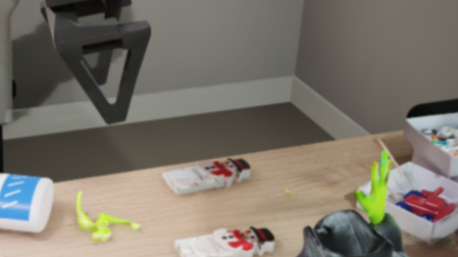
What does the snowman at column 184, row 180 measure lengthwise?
3.2 inches
